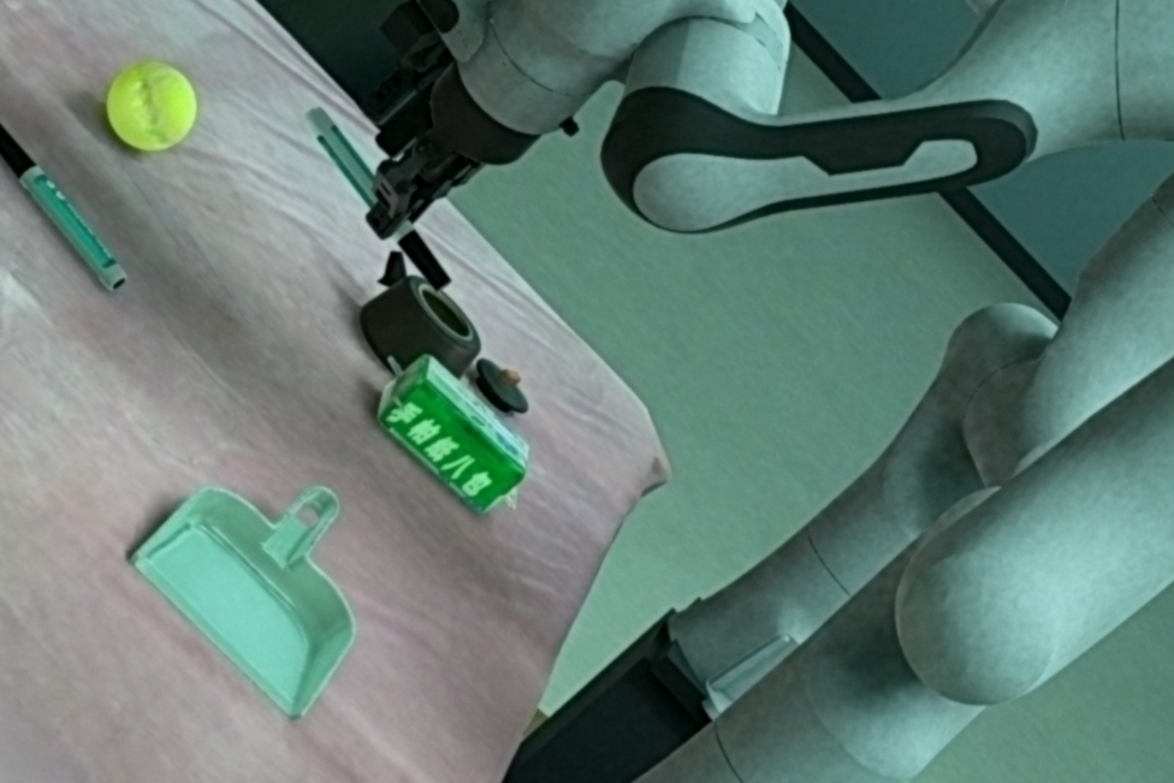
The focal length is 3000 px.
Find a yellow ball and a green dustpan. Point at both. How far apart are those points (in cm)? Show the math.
Yellow ball: pixel (156, 120), depth ~ 227.7 cm
Green dustpan: pixel (313, 626), depth ~ 193.5 cm
Offset across the image ~ 38.4 cm
Depth offset = 227.7 - 193.5 = 34.2 cm
Distance = sqrt(offset across the image**2 + depth offset**2) = sqrt(38.4**2 + 34.2**2) = 51.4 cm
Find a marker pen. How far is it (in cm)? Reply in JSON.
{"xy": [361, 171], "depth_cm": 205.1}
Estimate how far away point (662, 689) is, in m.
2.392
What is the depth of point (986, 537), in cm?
178.8
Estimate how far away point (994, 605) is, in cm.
175.7
